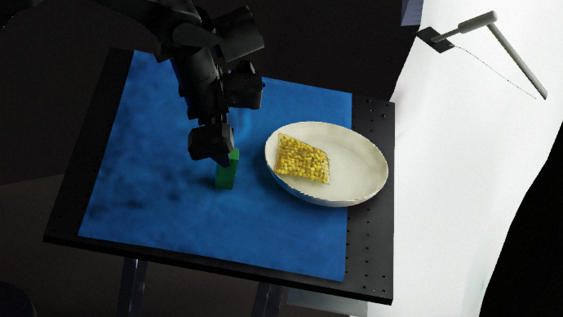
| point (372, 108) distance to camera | 2.07 metres. |
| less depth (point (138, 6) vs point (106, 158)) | Point (138, 6). |
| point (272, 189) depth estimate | 1.84 metres. |
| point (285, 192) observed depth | 1.84 metres. |
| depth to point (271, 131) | 1.96 metres. |
